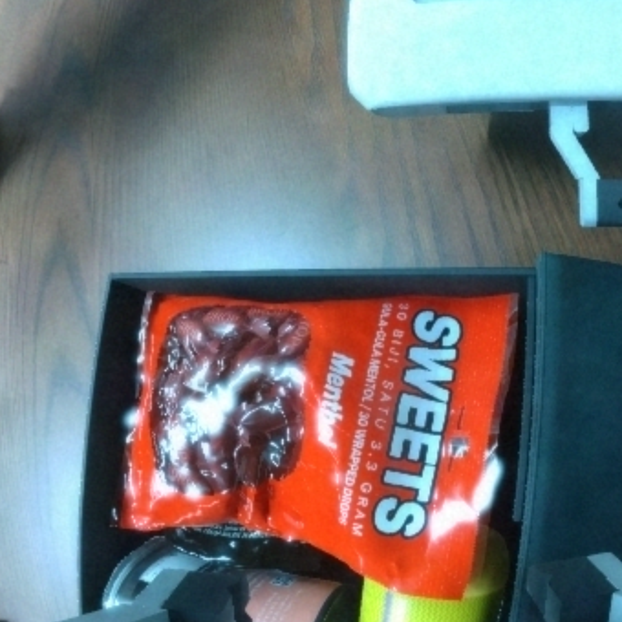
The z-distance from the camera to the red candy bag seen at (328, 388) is 17.5 cm.
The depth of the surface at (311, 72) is 30.8 cm.
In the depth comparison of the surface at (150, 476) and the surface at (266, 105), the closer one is the surface at (150, 476).
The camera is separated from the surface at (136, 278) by 22.0 cm.
